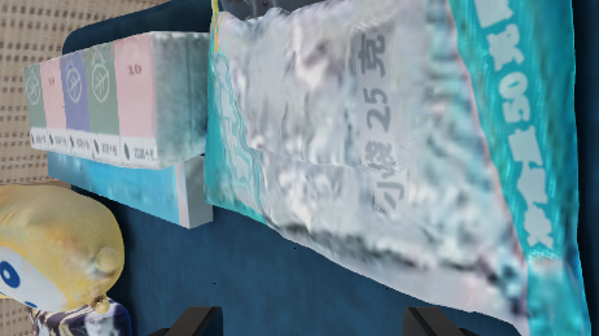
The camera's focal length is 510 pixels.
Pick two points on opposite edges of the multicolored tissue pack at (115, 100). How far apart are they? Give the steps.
Physical size ~ 8.0 cm
Opposite edges: (114, 164), (116, 40)
Apparent size = sqrt((116 - 114)**2 + (164 - 40)**2) = 124 px
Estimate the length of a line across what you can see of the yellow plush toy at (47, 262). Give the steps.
Physical size ~ 11.4 cm
Opposite edges: (46, 311), (51, 185)
Apparent size = sqrt((51 - 46)**2 + (311 - 185)**2) = 126 px
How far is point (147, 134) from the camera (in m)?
0.30
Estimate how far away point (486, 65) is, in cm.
16.5
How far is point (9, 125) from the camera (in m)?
0.88
